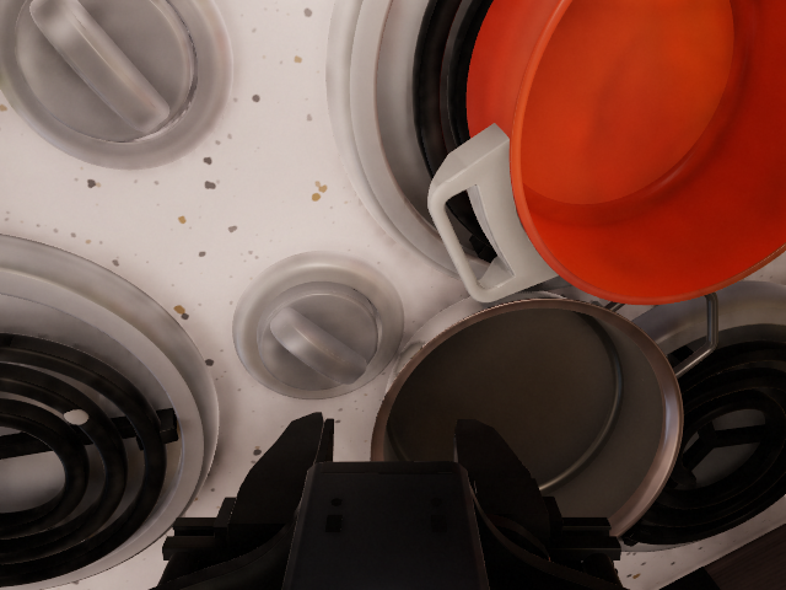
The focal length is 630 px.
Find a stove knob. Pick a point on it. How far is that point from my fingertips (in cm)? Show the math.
Where the fingertips would meet: pixel (389, 446), depth ≈ 18.3 cm
Stove knob: pixel (303, 318), depth ≈ 18.4 cm
Forward = object depth − fingertip depth = 18.4 − 18.3 = 0.1 cm
Right of the fingertips ≈ -2.5 cm
Down from the fingertips ≈ -3.7 cm
Straight-line distance = √(forward² + right² + down²) = √(0.1² + (-2.5)² + (-3.7)²) = 4.5 cm
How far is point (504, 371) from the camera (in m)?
0.217
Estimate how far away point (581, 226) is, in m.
0.172
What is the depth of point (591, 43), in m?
0.152
